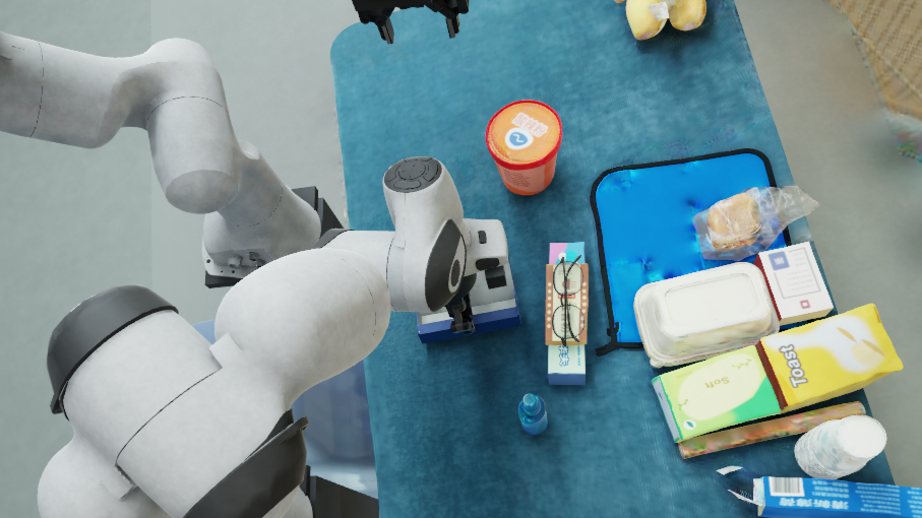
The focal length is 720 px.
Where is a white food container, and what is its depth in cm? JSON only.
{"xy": [720, 298], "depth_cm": 101.3}
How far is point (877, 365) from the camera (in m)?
0.946
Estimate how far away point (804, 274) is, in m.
1.033
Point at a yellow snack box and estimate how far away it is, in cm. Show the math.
Position in the image: (826, 362)
Edges: (817, 320), (841, 395)
Span in the image = sqrt((841 - 817)^2 + (395 - 320)^2) = 79 px
True span: about 10.5 cm
Distance = focal length * true span / span in the image = 720 * 10.5 / 79 = 95.7 cm
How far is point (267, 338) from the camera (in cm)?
52.4
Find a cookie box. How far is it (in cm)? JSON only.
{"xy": [562, 368], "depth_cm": 106.5}
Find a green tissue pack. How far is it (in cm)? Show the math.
Position in the image: (737, 393)
Edges: (704, 360), (726, 426)
Span in the image = sqrt((726 - 704)^2 + (426 - 360)^2) = 70 px
True span: about 9.5 cm
Distance = focal length * true span / span in the image = 720 * 9.5 / 70 = 97.7 cm
